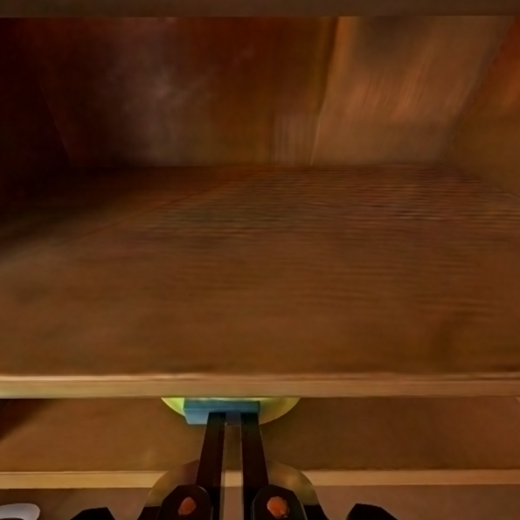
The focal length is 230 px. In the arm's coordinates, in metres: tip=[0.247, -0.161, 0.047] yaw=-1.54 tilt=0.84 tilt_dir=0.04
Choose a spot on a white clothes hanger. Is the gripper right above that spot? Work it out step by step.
White clothes hanger: at (31, 513)
Where the gripper would land: (234, 443)
Gap right in the picture ~ -0.152 m
Gap up in the picture ~ -0.007 m
Picture right, in the arm's axes = (cos(yaw), sin(yaw)) = (cos(-1.54), sin(-1.54)) = (0.031, -1.000)
Picture up, in the arm's axes = (-sin(yaw), cos(yaw)) = (1.000, 0.031)
Move = gap right * picture right + gap up * picture up = -0.152 * (0.031, -1.000) + (-0.007) * (1.000, 0.031) = (-0.012, 0.152) m
Goal = tip + move = (0.247, -0.161) + (-0.012, 0.152) = (0.235, -0.009) m
Distance to move = sqrt((-0.012)**2 + 0.152**2) = 0.152 m
Lined up (within 0.02 m)? 0.152 >= 0.02, so no
